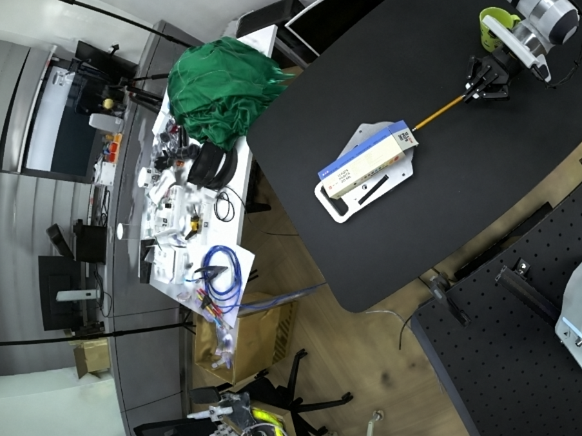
In this photo, of the silver metal plate located at (401, 174) and pixel (151, 211), the more distant one is pixel (151, 211).
The offset in depth of pixel (508, 236) relative to the green cloth located at (238, 85) is 146 millimeters.
The front-to-back separation from pixel (577, 96) back to pixel (163, 183) is 812 millimeters.
The direct distance between pixel (520, 47) and the green cloth located at (238, 85) works out to 798 millimeters.
The depth of pixel (367, 58) is 691 millimeters.
Along the camera's viewing axis, pixel (354, 230) is 686 millimeters out.
From the lens, pixel (520, 47) is about 304 millimeters away.
